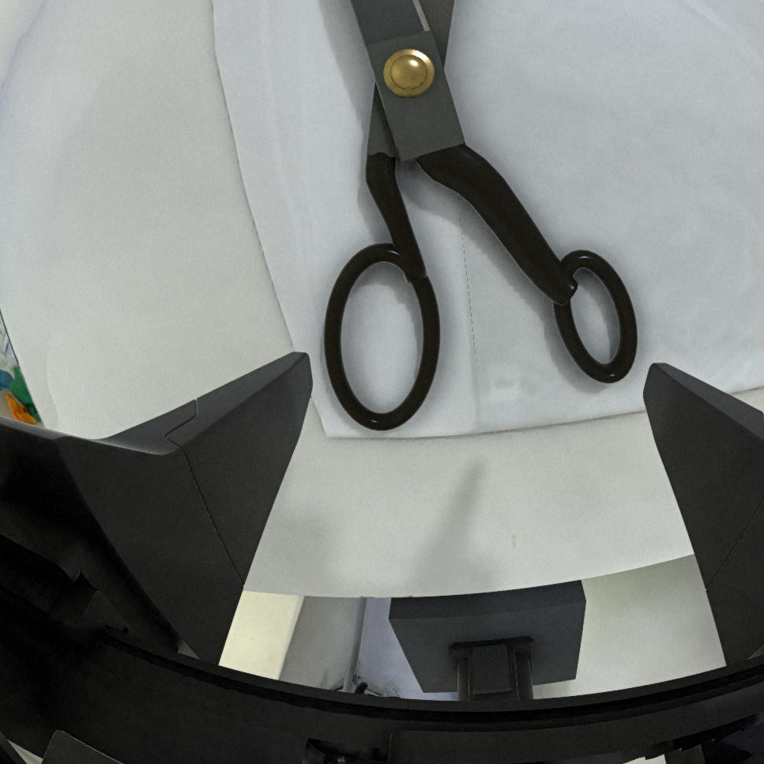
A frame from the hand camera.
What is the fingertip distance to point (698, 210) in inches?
5.1
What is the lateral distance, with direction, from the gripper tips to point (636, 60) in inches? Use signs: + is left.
-2.5
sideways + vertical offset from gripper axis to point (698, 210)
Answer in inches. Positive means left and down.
(-3.8, -1.3)
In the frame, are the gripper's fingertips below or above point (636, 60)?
below
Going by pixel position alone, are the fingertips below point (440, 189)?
yes
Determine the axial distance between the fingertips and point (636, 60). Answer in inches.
3.4
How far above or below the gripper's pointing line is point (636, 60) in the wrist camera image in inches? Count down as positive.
-3.6
